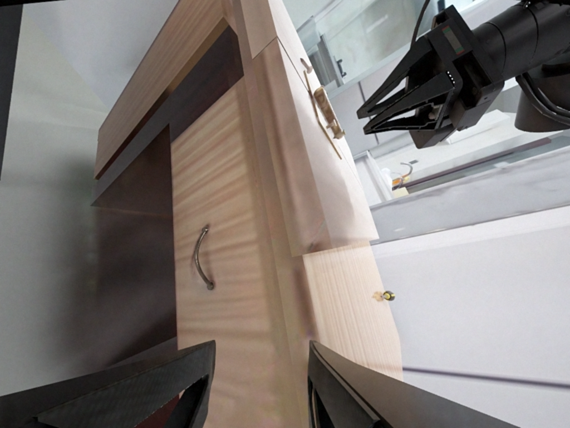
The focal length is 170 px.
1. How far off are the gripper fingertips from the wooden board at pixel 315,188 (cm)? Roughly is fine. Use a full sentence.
The distance from the fingertips to the wooden board at pixel 315,188 is 9 centimetres.
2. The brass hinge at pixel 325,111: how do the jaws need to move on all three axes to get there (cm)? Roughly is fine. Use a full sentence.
Along the gripper's own axes, the brass hinge at pixel 325,111 is offset from the fingertips by 6 centimetres to the right, 21 centimetres up and 12 centimetres forward.
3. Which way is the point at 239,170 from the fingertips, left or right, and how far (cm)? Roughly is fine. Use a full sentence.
The side offset from the fingertips to the point at 239,170 works out to 4 centimetres to the left.
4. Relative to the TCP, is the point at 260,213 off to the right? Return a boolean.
false
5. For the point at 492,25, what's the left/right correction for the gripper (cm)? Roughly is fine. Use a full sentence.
The horizontal offset in the image from the tool tip to the point at 492,25 is 19 centimetres to the right.
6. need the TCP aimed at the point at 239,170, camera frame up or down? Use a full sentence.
In the camera picture, the vertical way to aim at the point at 239,170 is up.
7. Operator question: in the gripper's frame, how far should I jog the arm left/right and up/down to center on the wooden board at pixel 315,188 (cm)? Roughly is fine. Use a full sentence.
To center the wooden board at pixel 315,188 on the tool axis, the gripper moves 3 centimetres to the right and 8 centimetres up.
